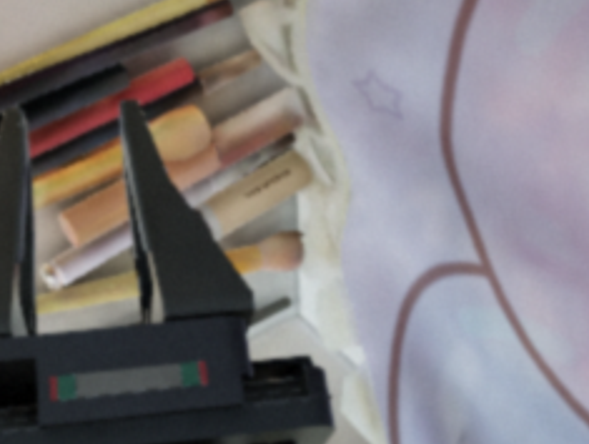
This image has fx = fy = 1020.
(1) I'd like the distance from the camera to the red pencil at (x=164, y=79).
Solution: Around 14.3 inches.
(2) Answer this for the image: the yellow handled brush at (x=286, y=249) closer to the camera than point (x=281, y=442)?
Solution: nope
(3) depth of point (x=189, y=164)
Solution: 15.2 inches.
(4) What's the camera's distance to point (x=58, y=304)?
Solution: Maybe 15.3 inches.
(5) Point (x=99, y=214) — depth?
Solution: Estimated at 14.6 inches.
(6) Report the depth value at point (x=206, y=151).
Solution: Its depth is about 15.4 inches.
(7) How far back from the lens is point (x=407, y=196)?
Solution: It's 14.3 inches away.
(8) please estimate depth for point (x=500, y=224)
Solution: The camera is 12.5 inches from point (x=500, y=224).
